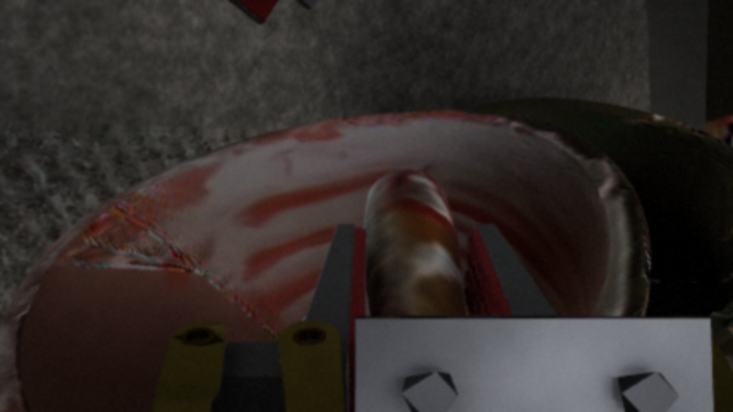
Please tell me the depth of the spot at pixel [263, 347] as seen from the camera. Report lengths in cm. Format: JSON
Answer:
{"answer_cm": 12.2}
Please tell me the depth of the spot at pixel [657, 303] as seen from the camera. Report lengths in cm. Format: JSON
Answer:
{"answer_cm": 106.3}
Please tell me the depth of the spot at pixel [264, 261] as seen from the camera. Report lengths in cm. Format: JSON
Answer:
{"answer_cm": 41.0}
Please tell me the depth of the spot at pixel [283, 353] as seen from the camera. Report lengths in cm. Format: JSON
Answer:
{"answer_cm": 11.2}
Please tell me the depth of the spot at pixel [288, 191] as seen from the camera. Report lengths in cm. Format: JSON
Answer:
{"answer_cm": 40.4}
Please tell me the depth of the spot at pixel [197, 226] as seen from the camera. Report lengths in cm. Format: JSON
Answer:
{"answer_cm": 38.7}
